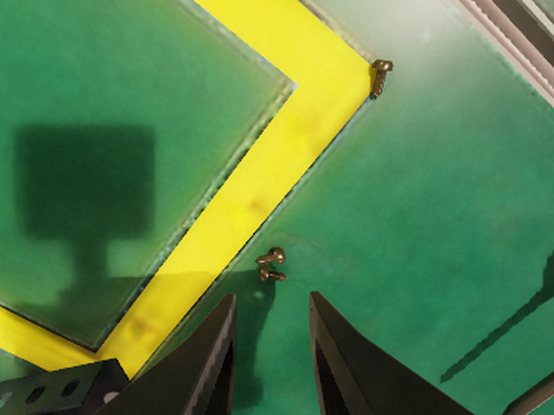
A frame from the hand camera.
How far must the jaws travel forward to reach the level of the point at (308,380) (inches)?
0.9 inches
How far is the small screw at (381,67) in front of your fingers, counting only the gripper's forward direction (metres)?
0.030 metres
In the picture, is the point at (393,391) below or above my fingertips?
Below
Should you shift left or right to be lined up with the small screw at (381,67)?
Right
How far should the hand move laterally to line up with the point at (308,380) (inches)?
Right by 0.7 inches
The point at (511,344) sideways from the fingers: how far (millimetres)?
Right by 115 millimetres
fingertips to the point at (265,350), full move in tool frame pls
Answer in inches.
Left by 0.1 inches; down by 1.9 inches; forward by 1.0 inches
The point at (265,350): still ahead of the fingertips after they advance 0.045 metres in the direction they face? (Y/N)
N
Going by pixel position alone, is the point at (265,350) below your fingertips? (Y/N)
Y
